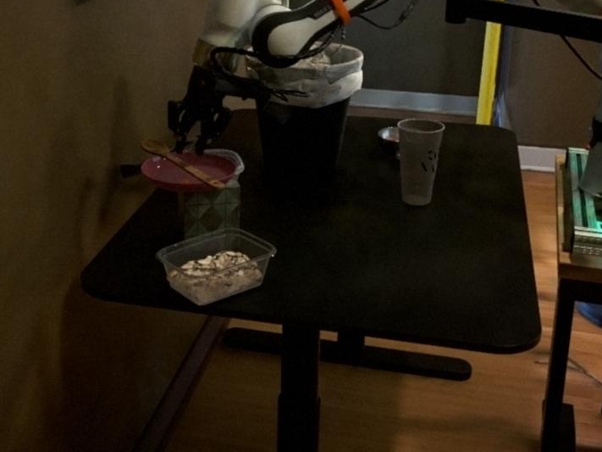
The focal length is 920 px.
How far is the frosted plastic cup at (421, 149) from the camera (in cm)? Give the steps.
Actual size ≈ 18.7 cm
Edges: (421, 118), (421, 205)
Size in pixels = 205 - 118 = 87 px
Distance = focal length · actual size / size in pixels = 920 · 18.7 / 87 = 197.7 cm
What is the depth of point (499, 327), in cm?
150.2
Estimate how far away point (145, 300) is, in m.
1.62
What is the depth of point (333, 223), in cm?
191.7
